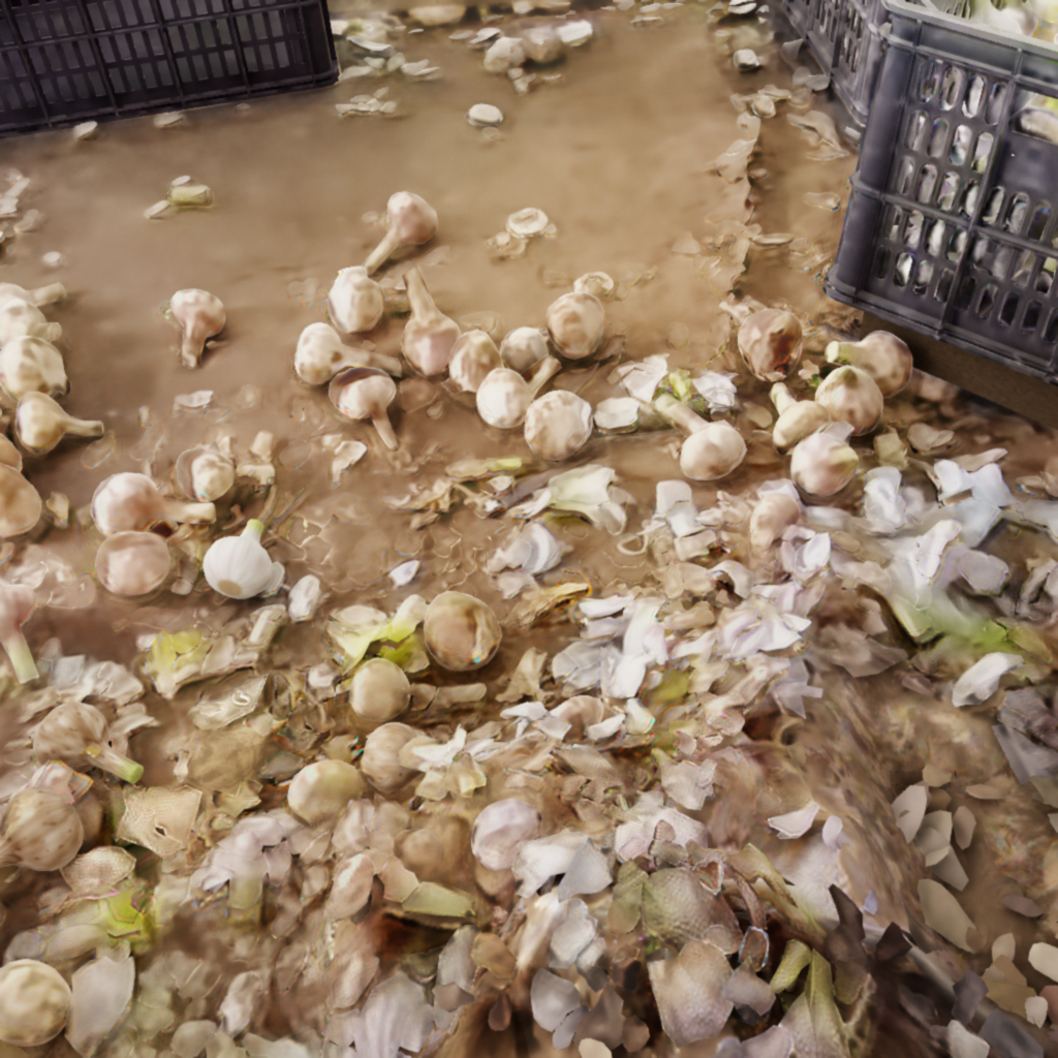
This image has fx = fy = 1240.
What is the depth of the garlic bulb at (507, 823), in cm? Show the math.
Real span ≈ 4.0 cm
Edge pixels: (479, 860), (524, 802)
Span in pixels = sqrt((524 - 479)^2 + (860 - 802)^2) = 73 px
Depth = focal length * real span / span in pixels = 1240 * 4.0 / 73 = 67.9 cm
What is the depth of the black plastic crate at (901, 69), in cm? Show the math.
Real span ≈ 22.9 cm
Edge pixels: (939, 340), (1003, 28)
Span in pixels = sqrt((1003 - 939)^2 + (340 - 28)^2) = 318 px
Depth = focal length * real span / span in pixels = 1240 * 22.9 / 318 = 89.3 cm
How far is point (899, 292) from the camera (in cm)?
94.7
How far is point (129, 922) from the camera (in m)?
0.729
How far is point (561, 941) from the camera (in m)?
0.604
